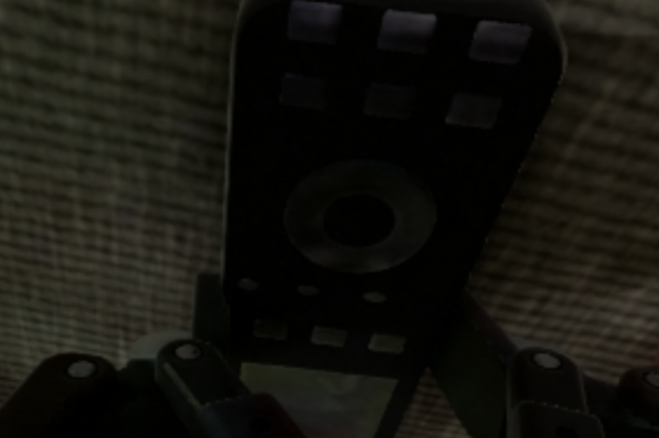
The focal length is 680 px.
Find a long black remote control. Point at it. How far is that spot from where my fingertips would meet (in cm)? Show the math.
Where the fingertips would meet: at (325, 304), depth ~ 17.2 cm
Long black remote control: at (397, 158), depth ~ 12.0 cm
Ahead = object depth - fingertip depth = 12.0 - 17.2 = -5.2 cm
Right of the fingertips ~ 0.7 cm
Down from the fingertips ~ -2.7 cm
Straight-line distance = sqrt(ahead**2 + right**2 + down**2) = sqrt((-5.2)**2 + 0.7**2 + (-2.7)**2) = 5.9 cm
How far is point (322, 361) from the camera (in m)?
0.169
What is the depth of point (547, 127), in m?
0.138
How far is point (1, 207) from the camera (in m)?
0.174
